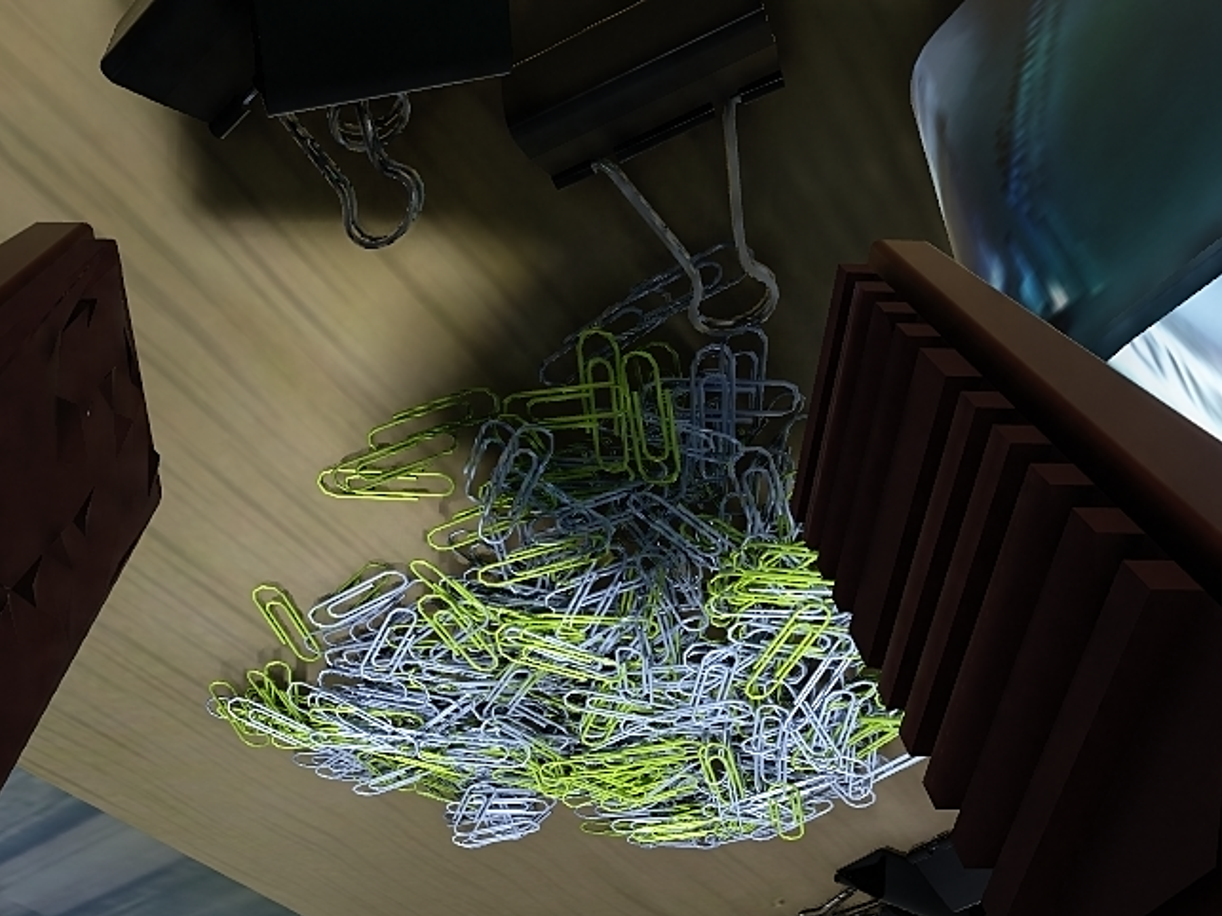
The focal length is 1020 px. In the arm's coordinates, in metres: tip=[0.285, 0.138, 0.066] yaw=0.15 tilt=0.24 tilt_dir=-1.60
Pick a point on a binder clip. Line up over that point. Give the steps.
Binder clip: at (671, 80)
Spot straight below the gripper: above the picture
Offset right in the picture ≈ 0.024 m
Offset up in the picture ≈ -0.016 m
Picture right, in the arm's axes = (cos(yaw), sin(yaw)) = (cos(0.15), sin(0.15)) = (0.989, 0.149)
Picture up, in the arm's axes = (-sin(yaw), cos(yaw)) = (-0.149, 0.989)
Move = offset right × picture right + offset up × picture up = 0.024 × (0.989, 0.149) + (-0.016) × (-0.149, 0.989) = (0.026, -0.012) m
Target = tip + move = (0.285, 0.138) + (0.026, -0.012) = (0.311, 0.126) m
Distance to move = √(0.026² + (-0.012)²) = 0.029 m
Lined up to begin with (within 0.02 m)? 0.029 ≥ 0.02, so no
